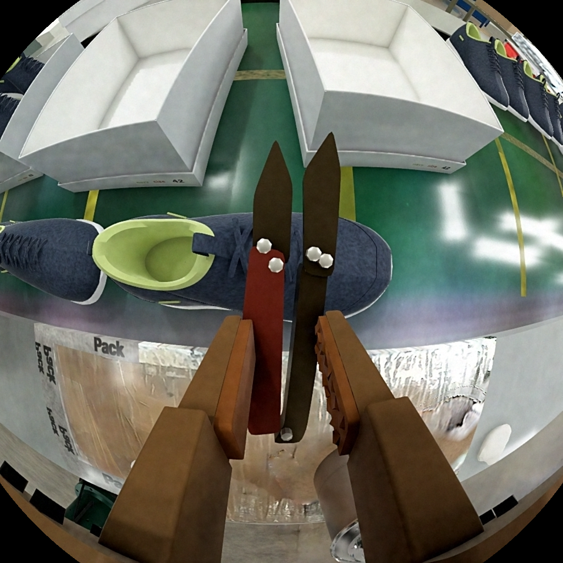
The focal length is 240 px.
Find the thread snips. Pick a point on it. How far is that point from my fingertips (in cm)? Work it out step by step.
Where the fingertips would meet: pixel (284, 335), depth ≈ 6.6 cm
Thread snips: pixel (317, 225), depth ≈ 6.4 cm
Ahead = object depth - fingertip depth = 6.4 - 6.6 = -0.2 cm
Right of the fingertips ≈ 0.9 cm
Down from the fingertips ≈ -3.1 cm
Total distance = √(ahead² + right² + down²) = √((-0.2)² + 0.9² + (-3.1)²) = 3.2 cm
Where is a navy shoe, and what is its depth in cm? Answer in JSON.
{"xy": [165, 247], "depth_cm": 21.1}
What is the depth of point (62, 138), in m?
0.19
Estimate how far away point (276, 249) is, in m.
0.07
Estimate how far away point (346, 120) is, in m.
0.18
